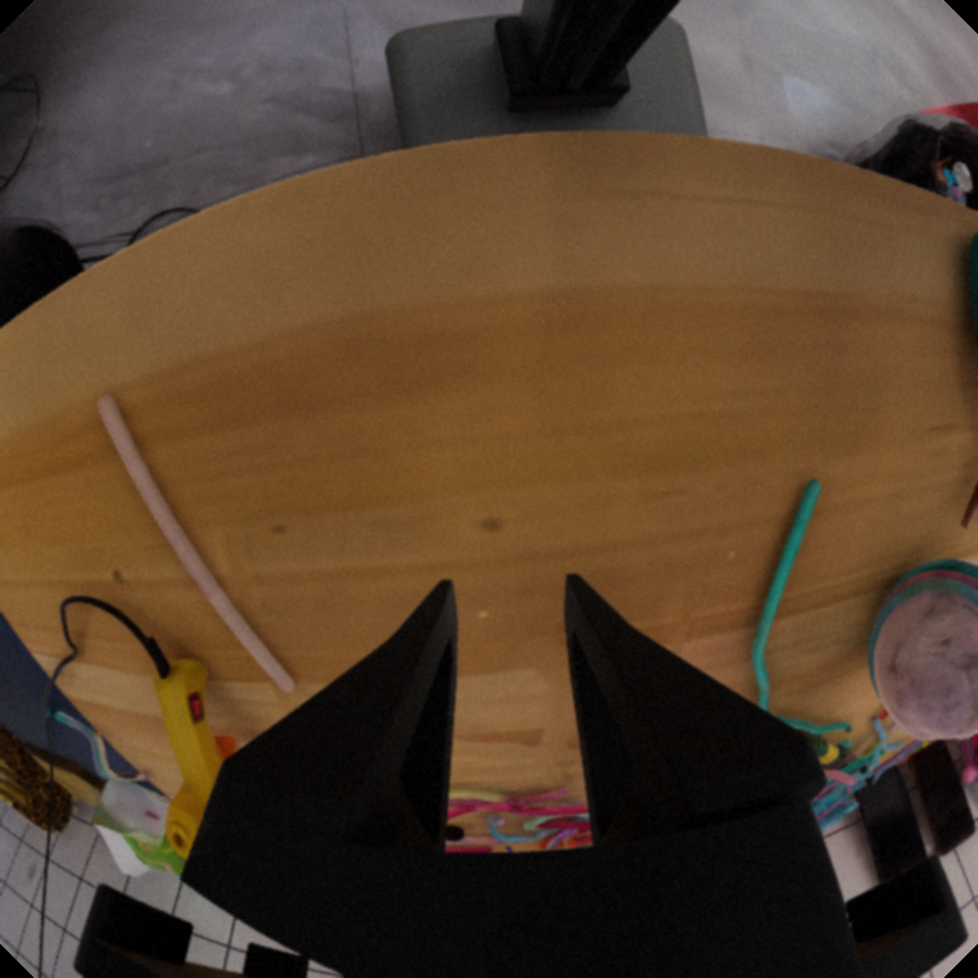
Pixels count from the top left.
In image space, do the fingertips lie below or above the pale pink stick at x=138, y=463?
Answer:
Below
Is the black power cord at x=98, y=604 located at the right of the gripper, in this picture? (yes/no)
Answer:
No
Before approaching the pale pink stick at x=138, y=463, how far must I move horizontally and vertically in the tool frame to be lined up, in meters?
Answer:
Left: 0.141 m; up: 0.020 m
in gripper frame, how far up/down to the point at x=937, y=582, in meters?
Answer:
Down: 0.032 m
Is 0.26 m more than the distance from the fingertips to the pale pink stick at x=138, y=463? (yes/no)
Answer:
Yes
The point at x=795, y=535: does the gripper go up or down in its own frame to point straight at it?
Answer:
Down
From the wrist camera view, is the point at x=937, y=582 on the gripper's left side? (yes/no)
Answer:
No
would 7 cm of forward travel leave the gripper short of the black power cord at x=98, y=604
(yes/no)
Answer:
No
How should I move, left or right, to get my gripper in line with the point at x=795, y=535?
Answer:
Right
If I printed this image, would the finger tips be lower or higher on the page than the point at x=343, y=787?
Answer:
Higher
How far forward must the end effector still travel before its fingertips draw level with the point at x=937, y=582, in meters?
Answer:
About 0.019 m
